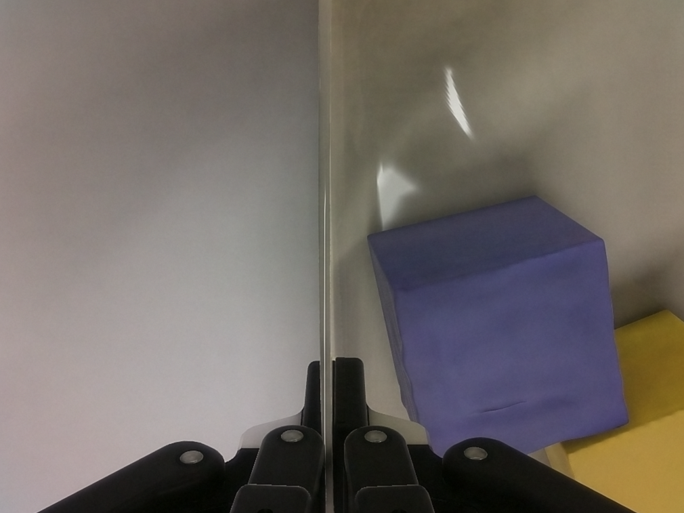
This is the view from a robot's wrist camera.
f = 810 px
Pixel (131,471) to the purple cube @ (464,355), how far in m?
Answer:
0.114
Let me know the depth of the purple cube @ (464,355). I need it in m.
Answer:
0.230
Which is at a greater distance from the camera, pixel (360,303) or pixel (519,324)?
Answer:
pixel (360,303)
Figure out the depth difference between pixel (633,360) and the closer pixel (131,471)
I need it in m.
Answer:
0.128
Is the separation between pixel (468,50) and the camera under 0.11 m? Return a boolean.
Answer:
False
Let me check the distance from pixel (630,37) to pixel (519,324). I need it in m.
Answer:
0.108
How far is pixel (567,429) from me, looking through this camera in m?
Answer:
0.239
